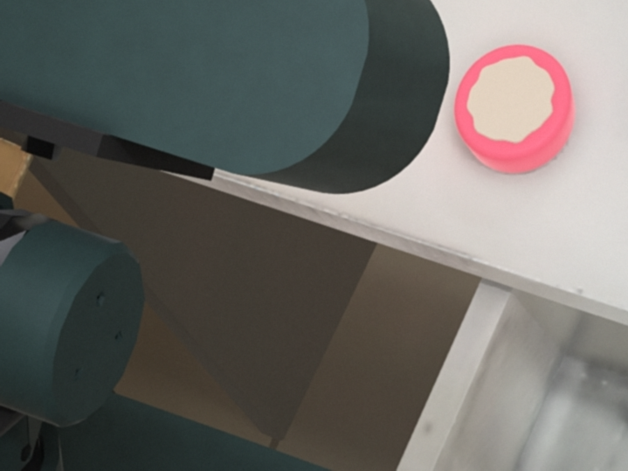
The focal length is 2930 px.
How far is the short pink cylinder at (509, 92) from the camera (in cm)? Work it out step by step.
True size ≈ 5.0 cm
Endpoints: (495, 49), (534, 168)
Size in the image = √((534 - 495)² + (168 - 49)²) = 125 px
Distance = focal length · true size / size in the image = 2930 · 5.0 / 125 = 117.2 cm
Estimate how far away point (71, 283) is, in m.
0.50
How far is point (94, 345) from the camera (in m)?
0.51
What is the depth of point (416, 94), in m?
0.50
